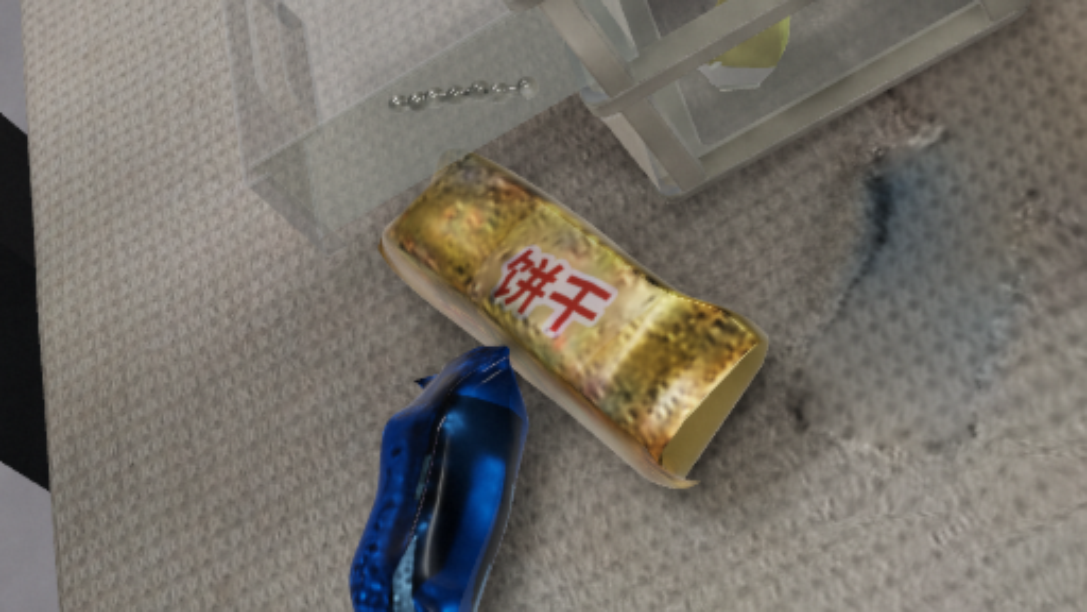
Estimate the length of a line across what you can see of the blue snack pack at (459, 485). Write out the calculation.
Actual size ~ 5.0 cm
Edges: (380, 466), (513, 499)
Size in the image = sqrt((513 - 380)**2 + (499 - 466)**2) = 137 px
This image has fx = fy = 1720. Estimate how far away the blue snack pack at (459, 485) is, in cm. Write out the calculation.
Depth = focal length * actual size / size in the image = 1720 * 5.0 / 137 = 62.8 cm
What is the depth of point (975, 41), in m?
0.643
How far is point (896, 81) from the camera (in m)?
0.650
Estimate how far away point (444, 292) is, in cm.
66.2
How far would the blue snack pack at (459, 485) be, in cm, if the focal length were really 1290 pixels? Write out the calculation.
Depth = focal length * actual size / size in the image = 1290 * 5.0 / 137 = 47.1 cm
